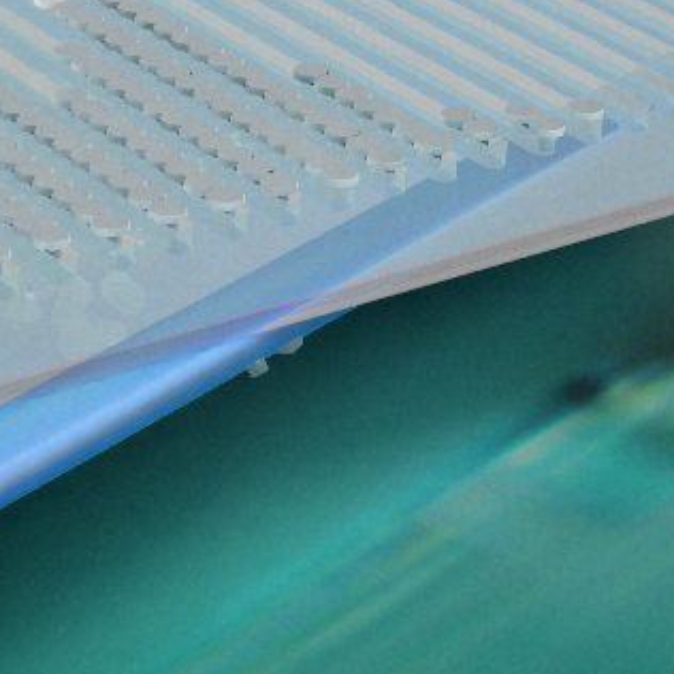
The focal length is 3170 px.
From the lens, point (414,143) is about 53.8 cm away.
The distance from the camera to point (165,111) comes out to 54.4 cm.
In camera coordinates, point (126,190) has a depth of 51.6 cm.
Measured from the camera, point (579,103) is 55.5 cm away.
In this image, the depth of point (9,105) is roughly 54.3 cm.
The straight-line distance between point (165,111) and point (126,190) is 3.2 cm.
In terms of distance to the camera, between point (7,453) and point (218,50) the larger belongs to point (218,50).
Measured in 3D, the distance from point (579,103) to point (9,105) is 9.9 cm.
